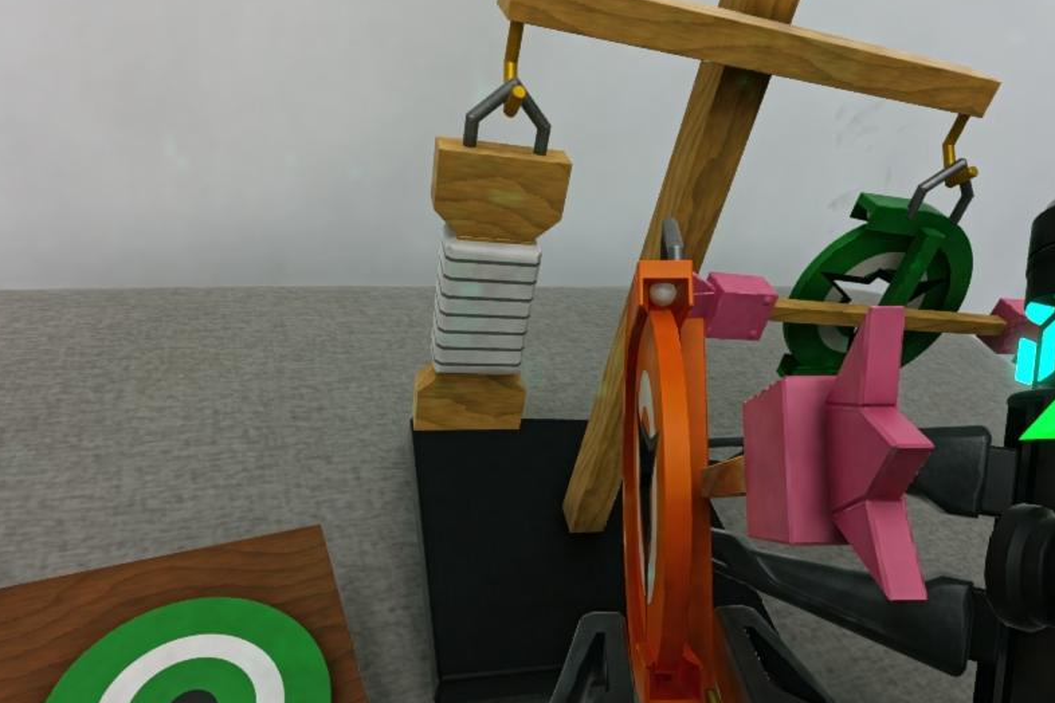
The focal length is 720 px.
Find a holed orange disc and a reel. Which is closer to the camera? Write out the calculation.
Holed orange disc: at (663, 460), depth ≈ 9.8 cm
Reel: at (532, 191), depth ≈ 16.5 cm
Depths: 9.8 < 16.5
Closer: holed orange disc
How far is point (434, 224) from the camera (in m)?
0.643
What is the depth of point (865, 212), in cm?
20.6
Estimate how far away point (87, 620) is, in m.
0.166
